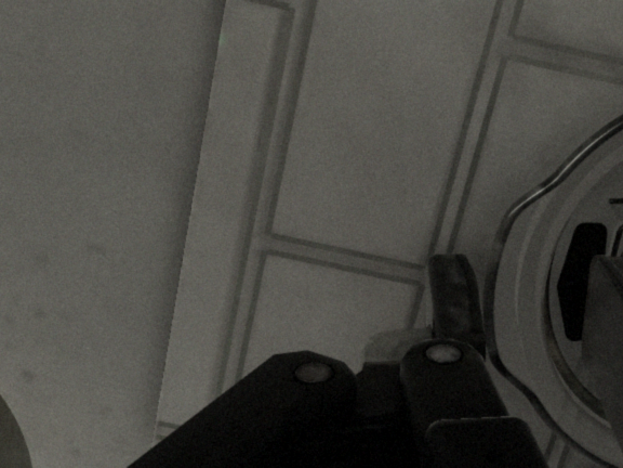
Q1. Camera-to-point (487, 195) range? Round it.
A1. 18 centimetres

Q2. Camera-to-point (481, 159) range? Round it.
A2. 18 centimetres

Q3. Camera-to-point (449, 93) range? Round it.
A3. 17 centimetres

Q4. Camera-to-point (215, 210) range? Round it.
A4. 18 centimetres

